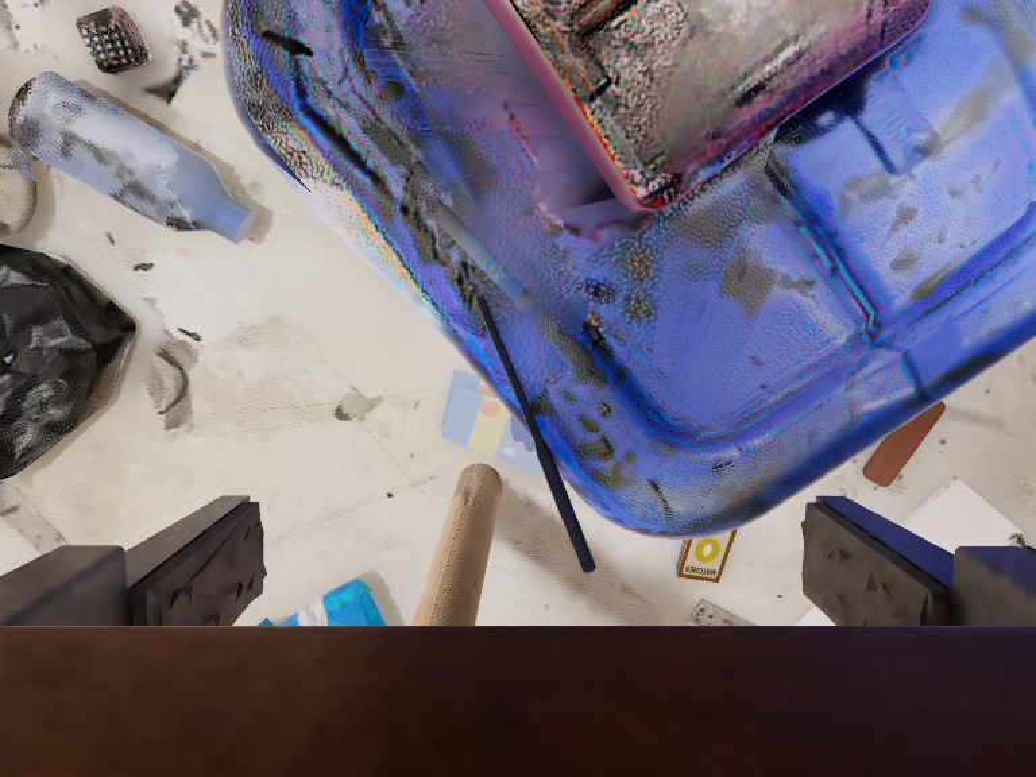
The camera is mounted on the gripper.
Determine the physical width of the small dark cube. Answer: 3.8 cm
Determine the physical width of the stained blue bottle. Answer: 5.8 cm
From the camera's point of view, is the small dark cube or the thin black rod farther away? Answer: the small dark cube
So how far is the long brown cylinder at pixel (475,503) from the small dark cube at pixel (118,26)? Answer: 41.9 cm
Straight-line distance, the stained blue bottle at pixel (165,178) to the thin black rod at pixel (573,530)? Answer: 42.2 cm
